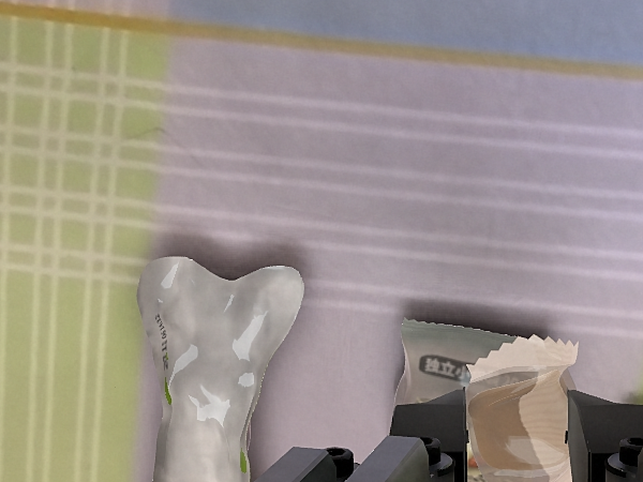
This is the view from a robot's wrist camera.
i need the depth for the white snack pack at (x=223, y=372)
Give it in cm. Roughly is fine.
30
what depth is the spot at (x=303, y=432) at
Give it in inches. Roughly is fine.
13
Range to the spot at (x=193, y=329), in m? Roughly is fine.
0.29
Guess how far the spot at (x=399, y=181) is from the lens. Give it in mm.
290
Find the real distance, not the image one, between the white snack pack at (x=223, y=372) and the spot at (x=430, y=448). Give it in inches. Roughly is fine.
6
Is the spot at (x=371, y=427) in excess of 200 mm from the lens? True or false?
True
